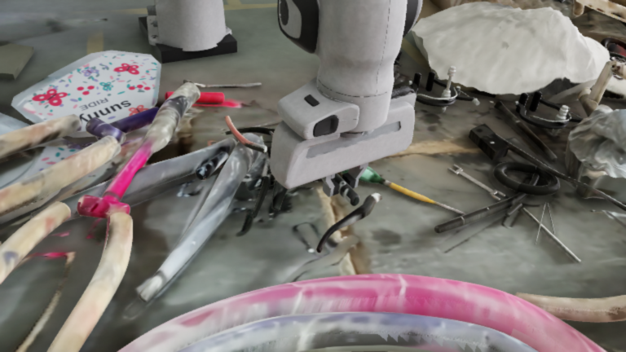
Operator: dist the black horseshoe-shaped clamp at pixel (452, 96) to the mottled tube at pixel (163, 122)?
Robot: roughly 0.552 m
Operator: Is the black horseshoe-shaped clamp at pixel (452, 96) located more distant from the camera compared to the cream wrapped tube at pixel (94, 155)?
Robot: yes
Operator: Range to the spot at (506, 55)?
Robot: roughly 1.042 m
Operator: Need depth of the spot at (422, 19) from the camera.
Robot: roughly 1.275 m
